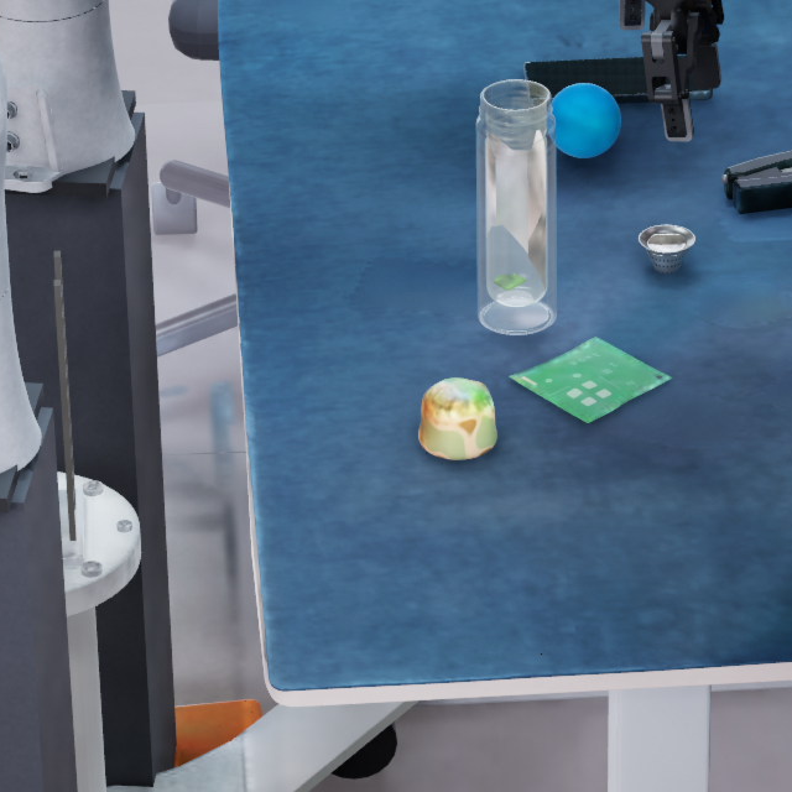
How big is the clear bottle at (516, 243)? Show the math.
Actual size ≈ 20.6 cm
Edge pixels: (516, 79), (516, 335)
Size in the image = 335 - 79 = 256 px
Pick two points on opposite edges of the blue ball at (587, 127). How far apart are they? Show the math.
Actual size ≈ 6.3 cm
Edge pixels: (583, 83), (591, 157)
Size in the image = sqrt((591 - 583)^2 + (157 - 83)^2) = 74 px
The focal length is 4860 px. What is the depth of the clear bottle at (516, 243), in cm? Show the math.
Depth = focal length * actual size / size in the image = 4860 * 20.6 / 256 = 391.1 cm
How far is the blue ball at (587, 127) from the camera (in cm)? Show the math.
Depth = focal length * actual size / size in the image = 4860 * 6.3 / 74 = 413.8 cm
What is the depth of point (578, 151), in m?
4.110
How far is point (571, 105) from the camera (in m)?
4.098
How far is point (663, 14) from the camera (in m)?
3.793
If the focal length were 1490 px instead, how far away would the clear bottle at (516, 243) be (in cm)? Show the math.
Depth = focal length * actual size / size in the image = 1490 * 20.6 / 256 = 119.9 cm
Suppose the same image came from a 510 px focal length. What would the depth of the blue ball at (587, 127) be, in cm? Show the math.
Depth = focal length * actual size / size in the image = 510 * 6.3 / 74 = 43.4 cm
